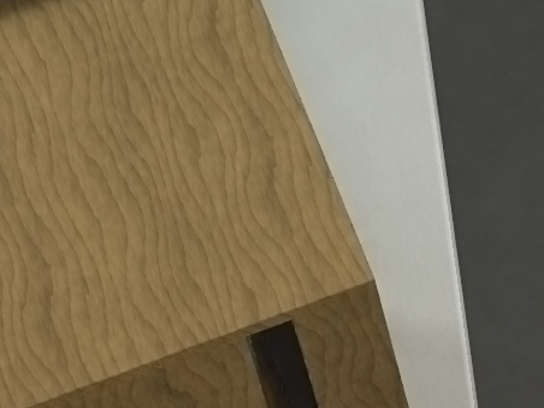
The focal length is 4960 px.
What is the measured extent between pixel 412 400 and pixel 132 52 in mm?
267

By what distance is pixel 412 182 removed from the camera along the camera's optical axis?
1.87 metres

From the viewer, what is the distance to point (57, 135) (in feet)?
5.23

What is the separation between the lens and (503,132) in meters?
2.80

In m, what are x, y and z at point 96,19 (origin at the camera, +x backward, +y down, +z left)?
(-1.614, -0.060, 0.057)

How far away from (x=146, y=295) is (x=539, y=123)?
1.26 meters

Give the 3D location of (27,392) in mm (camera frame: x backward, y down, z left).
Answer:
(-1547, 59, 76)

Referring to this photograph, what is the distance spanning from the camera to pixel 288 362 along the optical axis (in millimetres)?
1621

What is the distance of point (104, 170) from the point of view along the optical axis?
158.4 cm

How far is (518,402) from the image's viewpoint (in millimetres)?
2711

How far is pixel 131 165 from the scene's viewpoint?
158.4 centimetres

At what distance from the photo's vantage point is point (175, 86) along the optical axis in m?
1.60

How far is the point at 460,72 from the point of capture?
2.82m

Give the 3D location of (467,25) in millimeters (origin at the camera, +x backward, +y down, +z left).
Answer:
(-2839, -102, -112)
